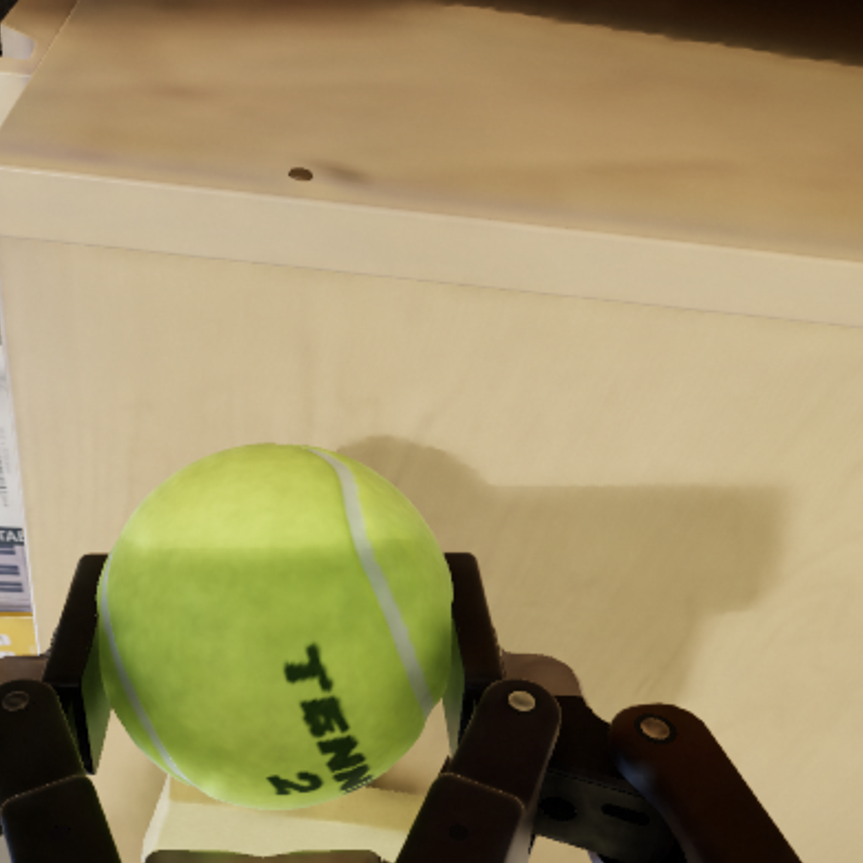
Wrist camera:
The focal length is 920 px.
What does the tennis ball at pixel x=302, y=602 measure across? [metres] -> approx. 0.059 m
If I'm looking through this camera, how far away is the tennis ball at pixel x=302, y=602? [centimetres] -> approx. 13.9 cm
